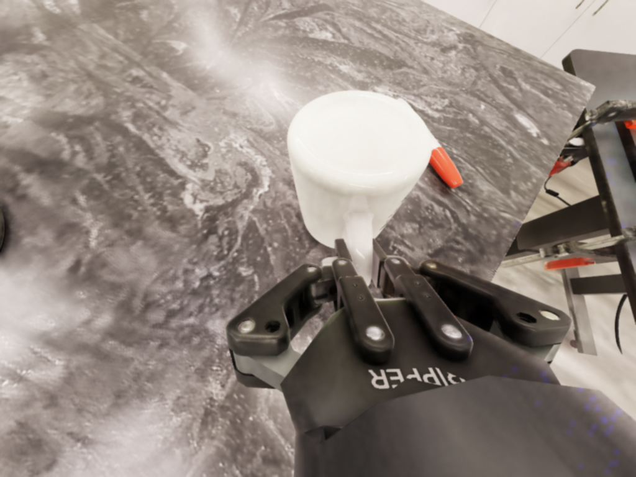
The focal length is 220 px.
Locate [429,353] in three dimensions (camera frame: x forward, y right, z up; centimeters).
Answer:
(7.0, 3.6, -3.7)

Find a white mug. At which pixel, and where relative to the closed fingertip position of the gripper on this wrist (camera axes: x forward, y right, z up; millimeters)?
[331,146], offset (-31, -20, 68)

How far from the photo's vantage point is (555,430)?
29 millimetres

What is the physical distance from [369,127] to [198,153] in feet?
0.722

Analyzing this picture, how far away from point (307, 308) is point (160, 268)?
19.2 cm

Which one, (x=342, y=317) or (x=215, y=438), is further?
(x=215, y=438)

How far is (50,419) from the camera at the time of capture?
191mm

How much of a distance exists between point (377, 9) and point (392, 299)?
1.544 ft

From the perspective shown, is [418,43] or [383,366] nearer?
[383,366]

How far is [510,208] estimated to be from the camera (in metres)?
0.256

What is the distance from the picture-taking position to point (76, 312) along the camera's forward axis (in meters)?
0.215

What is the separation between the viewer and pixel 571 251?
358mm

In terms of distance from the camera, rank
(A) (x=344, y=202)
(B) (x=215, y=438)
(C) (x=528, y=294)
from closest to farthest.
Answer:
(A) (x=344, y=202), (B) (x=215, y=438), (C) (x=528, y=294)

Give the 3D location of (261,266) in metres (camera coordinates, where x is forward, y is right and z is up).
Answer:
(0.231, -0.060, -0.030)

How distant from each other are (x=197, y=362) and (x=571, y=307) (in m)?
1.685

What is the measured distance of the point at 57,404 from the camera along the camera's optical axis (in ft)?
0.638

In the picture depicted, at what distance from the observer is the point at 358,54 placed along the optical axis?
31.9 cm

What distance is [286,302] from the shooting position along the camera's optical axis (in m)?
0.096
